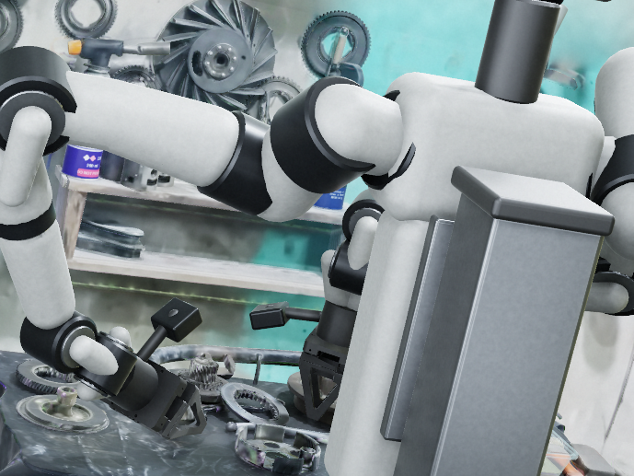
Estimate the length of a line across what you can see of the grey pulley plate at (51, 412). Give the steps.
Physical span ≈ 11.1 cm
Edge pixels: (18, 402), (106, 414)
Span in pixels = √((106 − 18)² + (414 − 402)²) = 89 px
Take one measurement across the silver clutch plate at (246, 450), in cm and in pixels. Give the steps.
Physical span ≈ 10.7 cm
Edge pixels: (235, 441), (319, 458)
Span in pixels = √((319 − 235)² + (458 − 441)²) = 86 px
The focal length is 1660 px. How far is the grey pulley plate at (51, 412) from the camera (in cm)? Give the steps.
Depth = focal length × physical span / span in pixels = 1660 × 11.1 / 89 = 207.0 cm
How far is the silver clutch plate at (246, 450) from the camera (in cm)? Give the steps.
Depth = focal length × physical span / span in pixels = 1660 × 10.7 / 86 = 206.5 cm
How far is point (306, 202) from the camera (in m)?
1.602
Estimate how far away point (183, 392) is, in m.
1.845
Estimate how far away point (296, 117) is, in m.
1.520
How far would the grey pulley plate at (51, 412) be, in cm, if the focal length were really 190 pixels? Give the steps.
Depth = focal length × physical span / span in pixels = 190 × 11.1 / 89 = 23.7 cm
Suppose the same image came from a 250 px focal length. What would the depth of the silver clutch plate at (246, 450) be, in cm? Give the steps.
Depth = focal length × physical span / span in pixels = 250 × 10.7 / 86 = 31.1 cm
